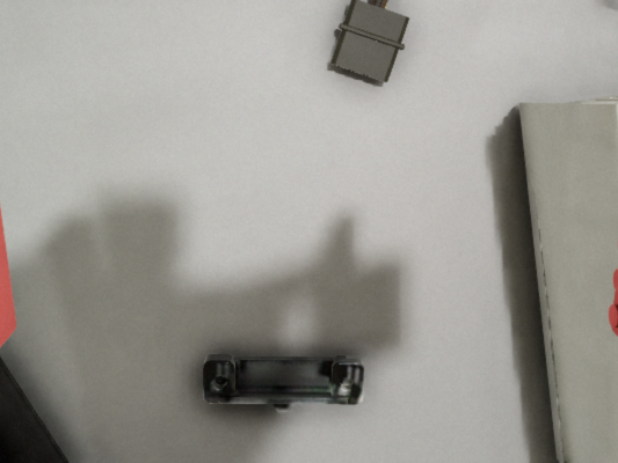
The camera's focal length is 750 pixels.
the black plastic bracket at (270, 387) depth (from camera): 284 millimetres.
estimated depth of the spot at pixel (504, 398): 294 millimetres.
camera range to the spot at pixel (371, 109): 273 millimetres.
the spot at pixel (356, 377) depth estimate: 280 millimetres.
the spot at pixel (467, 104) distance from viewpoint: 274 millimetres.
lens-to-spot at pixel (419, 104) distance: 274 millimetres.
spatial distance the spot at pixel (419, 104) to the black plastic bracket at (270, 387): 119 millimetres.
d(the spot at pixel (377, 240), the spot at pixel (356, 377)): 52 millimetres.
